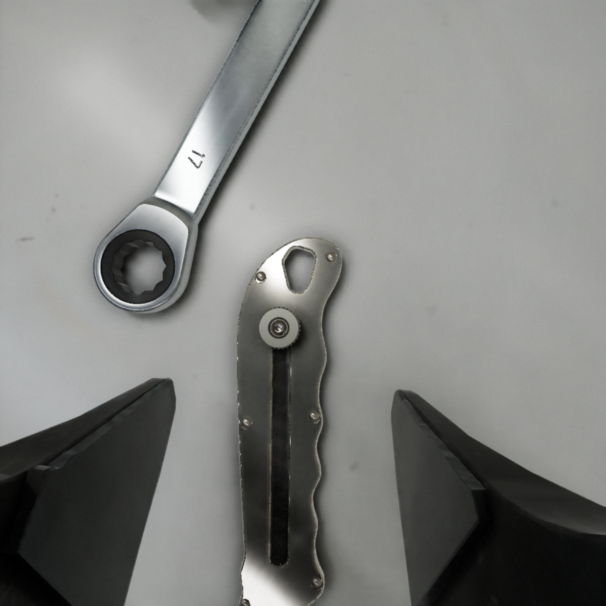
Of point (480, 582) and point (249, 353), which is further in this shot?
point (249, 353)

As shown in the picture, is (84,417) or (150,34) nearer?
(84,417)

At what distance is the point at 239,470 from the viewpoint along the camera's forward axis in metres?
0.201

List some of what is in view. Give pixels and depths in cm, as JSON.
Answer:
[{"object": "silver utility knife", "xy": [276, 410], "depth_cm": 19.5}, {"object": "large silver ratchet wrench", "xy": [211, 135], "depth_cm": 19.6}]

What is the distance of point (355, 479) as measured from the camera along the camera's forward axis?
0.656 feet

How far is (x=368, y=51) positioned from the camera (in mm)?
207

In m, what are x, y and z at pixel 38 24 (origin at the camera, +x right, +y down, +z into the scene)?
(-0.100, -0.105, 0.209)

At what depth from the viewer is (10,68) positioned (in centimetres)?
20.8

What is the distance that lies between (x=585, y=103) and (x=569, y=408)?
11.2cm

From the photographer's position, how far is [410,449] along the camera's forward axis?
12.5 cm

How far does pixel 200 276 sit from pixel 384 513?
0.109 meters

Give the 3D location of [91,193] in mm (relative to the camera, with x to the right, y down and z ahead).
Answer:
(-79, -41, 206)

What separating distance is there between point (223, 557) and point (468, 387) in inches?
4.24

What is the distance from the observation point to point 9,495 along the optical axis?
7.6cm

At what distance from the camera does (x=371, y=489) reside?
7.86 inches

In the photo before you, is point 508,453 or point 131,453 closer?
point 131,453

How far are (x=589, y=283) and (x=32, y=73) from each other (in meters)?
0.221

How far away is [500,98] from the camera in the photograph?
20.5 centimetres
